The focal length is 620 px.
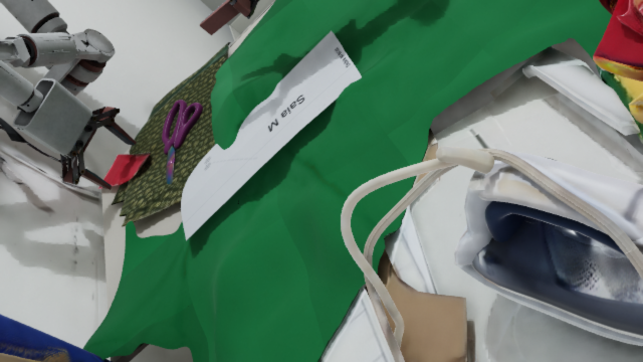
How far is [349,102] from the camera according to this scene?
71.8 centimetres

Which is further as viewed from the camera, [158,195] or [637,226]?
[158,195]

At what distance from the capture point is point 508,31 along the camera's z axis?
634 mm

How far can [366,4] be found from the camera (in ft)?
2.763

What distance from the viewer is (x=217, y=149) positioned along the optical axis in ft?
2.865

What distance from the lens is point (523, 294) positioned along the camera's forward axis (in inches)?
17.64

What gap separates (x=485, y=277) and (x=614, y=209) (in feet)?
0.431

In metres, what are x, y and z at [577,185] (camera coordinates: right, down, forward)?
(0.155, 0.003, 0.373)

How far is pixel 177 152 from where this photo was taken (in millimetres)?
987

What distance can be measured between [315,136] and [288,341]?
0.842ft

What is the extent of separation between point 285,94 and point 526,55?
0.336 m

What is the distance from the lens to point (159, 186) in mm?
957

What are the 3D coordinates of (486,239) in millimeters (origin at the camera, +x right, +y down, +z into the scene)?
(122, 43, 453)

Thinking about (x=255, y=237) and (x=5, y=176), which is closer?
(x=255, y=237)

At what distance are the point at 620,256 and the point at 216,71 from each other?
0.782 m

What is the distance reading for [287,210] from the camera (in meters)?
0.711

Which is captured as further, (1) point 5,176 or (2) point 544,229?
(1) point 5,176
